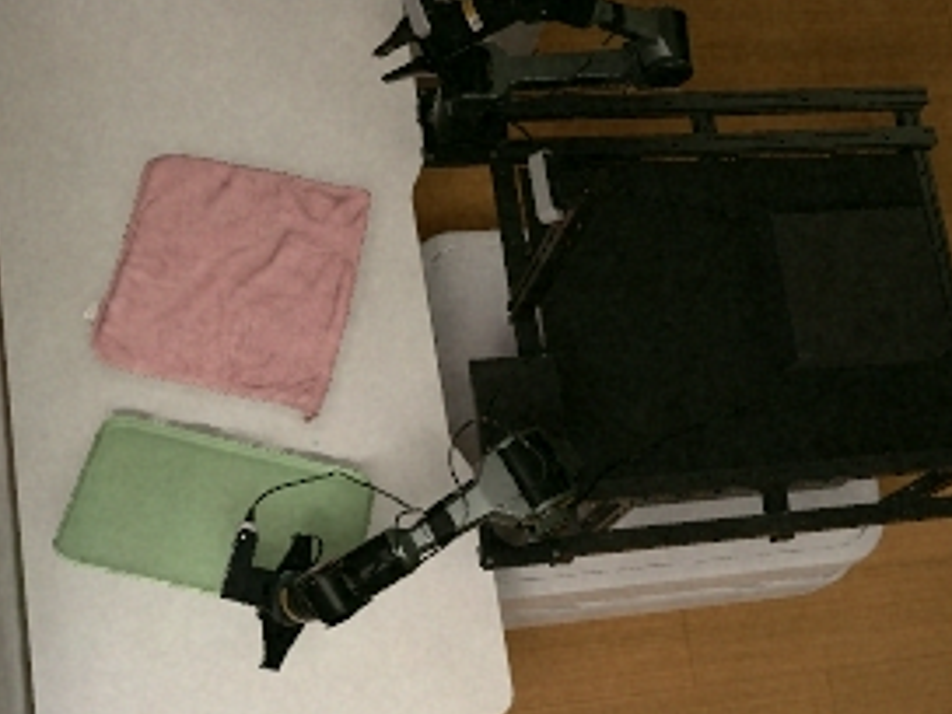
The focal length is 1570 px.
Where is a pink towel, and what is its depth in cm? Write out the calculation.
Position in the image: (243, 257)
Endpoints: (122, 246), (349, 309)
Apparent size = √((349 - 122)² + (309 - 246)²) = 236 px
Actual size ≈ 32.9 cm
Depth = focal length × actual size / apparent size = 1570 × 32.9 / 236 = 218.9 cm
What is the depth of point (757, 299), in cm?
240.9
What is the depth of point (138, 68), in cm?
230.6
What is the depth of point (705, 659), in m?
3.03
